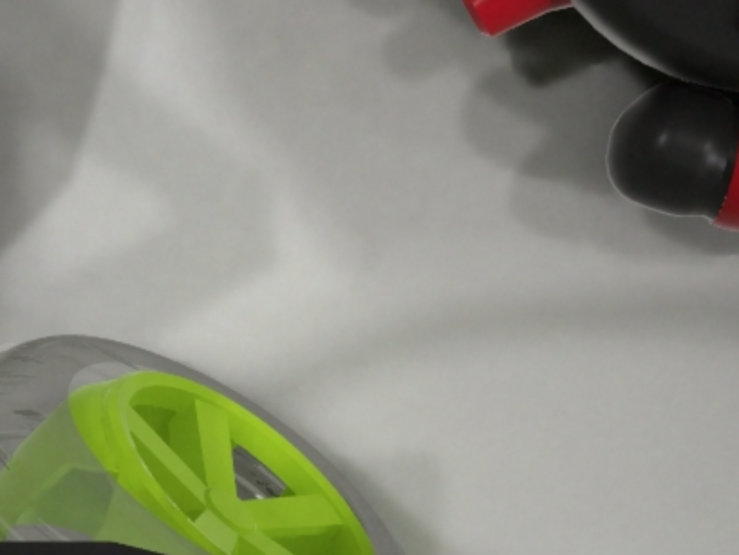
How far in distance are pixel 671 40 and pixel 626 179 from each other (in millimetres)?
19

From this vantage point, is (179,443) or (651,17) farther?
(179,443)

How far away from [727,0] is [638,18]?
0.034 feet

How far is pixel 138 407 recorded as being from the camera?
0.185 metres

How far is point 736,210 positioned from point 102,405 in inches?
3.26

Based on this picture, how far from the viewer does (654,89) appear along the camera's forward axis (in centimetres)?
16.9

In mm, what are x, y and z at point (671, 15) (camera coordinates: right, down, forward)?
(36, -31, 158)

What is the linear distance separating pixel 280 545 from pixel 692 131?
0.251 ft

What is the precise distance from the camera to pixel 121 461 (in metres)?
0.152

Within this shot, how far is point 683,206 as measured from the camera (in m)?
0.168

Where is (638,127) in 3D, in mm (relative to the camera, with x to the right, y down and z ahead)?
(34, -19, 165)

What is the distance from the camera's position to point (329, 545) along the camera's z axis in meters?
0.183

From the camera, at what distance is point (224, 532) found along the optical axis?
161mm

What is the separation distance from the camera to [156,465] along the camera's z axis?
163mm

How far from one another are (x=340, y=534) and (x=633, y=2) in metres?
0.081

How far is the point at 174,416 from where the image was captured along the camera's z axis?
0.183 meters

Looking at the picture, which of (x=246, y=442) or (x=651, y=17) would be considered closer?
(x=651, y=17)

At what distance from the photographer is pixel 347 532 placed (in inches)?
7.11

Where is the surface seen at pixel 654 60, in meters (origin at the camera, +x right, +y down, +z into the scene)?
(0.035, -0.027, 0.163)
